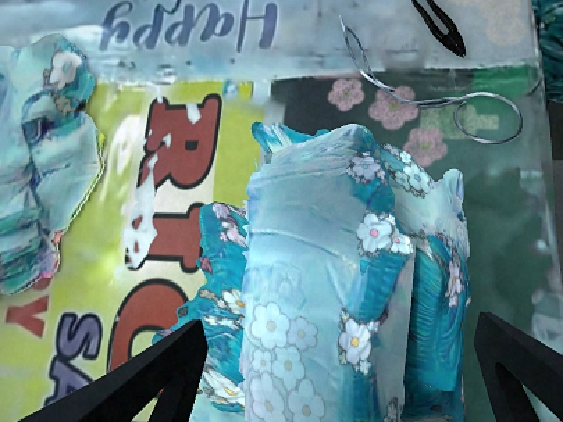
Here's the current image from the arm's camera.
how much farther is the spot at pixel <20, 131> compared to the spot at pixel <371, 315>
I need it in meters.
Just about 0.283m.

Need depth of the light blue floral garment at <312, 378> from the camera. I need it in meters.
Close to 0.172m.

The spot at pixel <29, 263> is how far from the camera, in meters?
Depth: 0.462m.

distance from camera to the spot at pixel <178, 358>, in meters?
0.098m from the camera.

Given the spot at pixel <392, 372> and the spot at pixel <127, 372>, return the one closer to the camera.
The spot at pixel <127, 372>.

